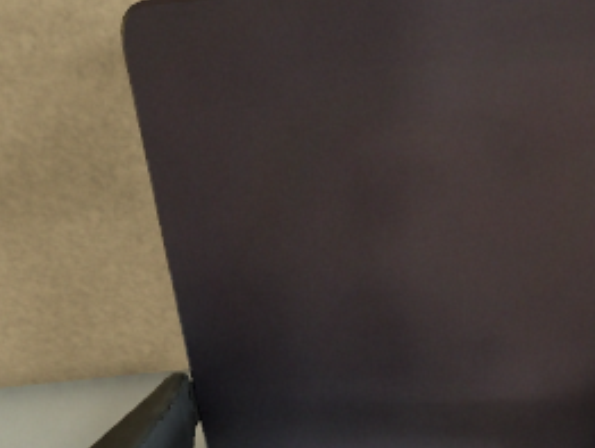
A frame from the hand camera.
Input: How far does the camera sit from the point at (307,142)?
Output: ~0.071 m
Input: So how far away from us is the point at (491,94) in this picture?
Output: ~0.061 m
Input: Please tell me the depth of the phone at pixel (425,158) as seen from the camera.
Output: ~0.068 m
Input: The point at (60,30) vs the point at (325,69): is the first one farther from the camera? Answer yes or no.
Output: Yes
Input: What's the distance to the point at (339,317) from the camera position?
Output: ~0.087 m
